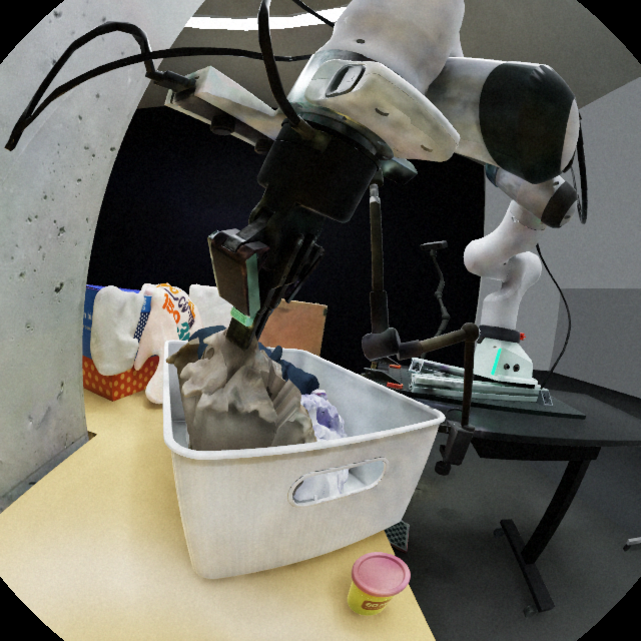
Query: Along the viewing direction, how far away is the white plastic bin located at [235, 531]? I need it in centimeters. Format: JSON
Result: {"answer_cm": 17.6}
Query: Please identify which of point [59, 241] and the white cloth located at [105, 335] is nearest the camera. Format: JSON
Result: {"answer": "point [59, 241]"}
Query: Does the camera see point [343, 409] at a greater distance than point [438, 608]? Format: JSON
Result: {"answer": false}
